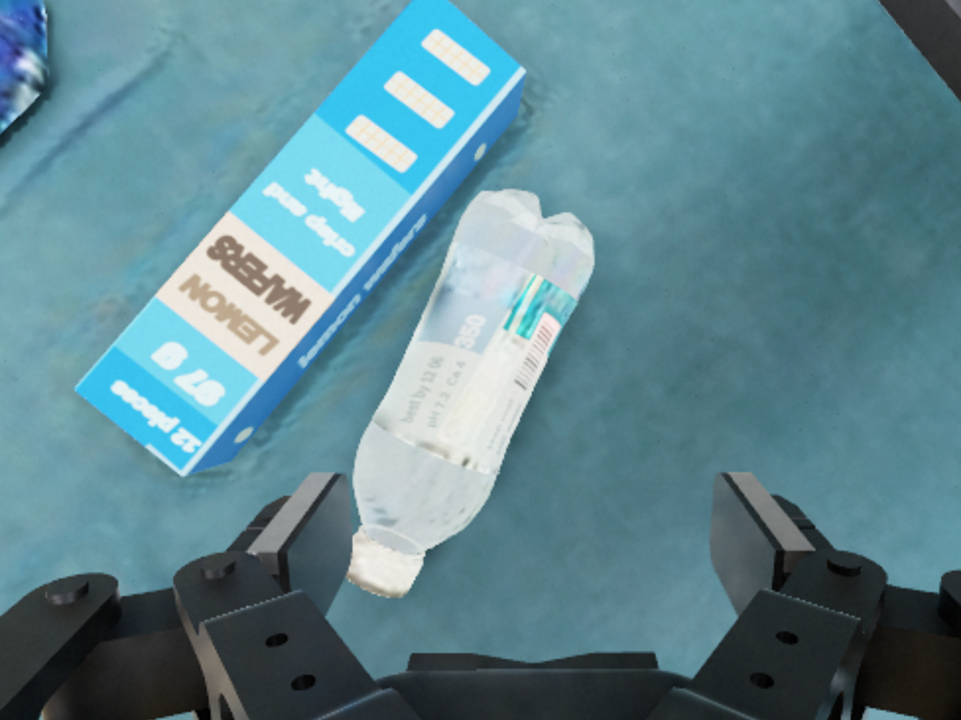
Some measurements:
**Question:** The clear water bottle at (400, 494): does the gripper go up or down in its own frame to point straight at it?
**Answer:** It's down.

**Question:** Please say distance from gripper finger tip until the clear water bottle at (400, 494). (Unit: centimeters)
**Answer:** About 12 centimeters straight-line.

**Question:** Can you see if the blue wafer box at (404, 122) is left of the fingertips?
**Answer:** yes

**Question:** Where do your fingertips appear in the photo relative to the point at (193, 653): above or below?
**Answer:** The fingertips appear above the point at (193, 653) in the photo.

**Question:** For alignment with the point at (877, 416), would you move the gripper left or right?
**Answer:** Hmm, right.

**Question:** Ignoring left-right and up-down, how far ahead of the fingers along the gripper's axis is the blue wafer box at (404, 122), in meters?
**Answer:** It's 0.15 meters.

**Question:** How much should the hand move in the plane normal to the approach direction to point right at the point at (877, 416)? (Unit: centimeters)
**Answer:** Move the gripper 17 centimeters right and 4 centimeters down.

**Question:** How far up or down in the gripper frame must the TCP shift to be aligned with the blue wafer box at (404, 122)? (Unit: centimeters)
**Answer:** Move 10 centimeters up.

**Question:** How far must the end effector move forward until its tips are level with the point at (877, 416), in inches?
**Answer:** It's 7 inches.

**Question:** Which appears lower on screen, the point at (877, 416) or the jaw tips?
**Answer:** In the shot, the jaw tips appear lower than the point at (877, 416).

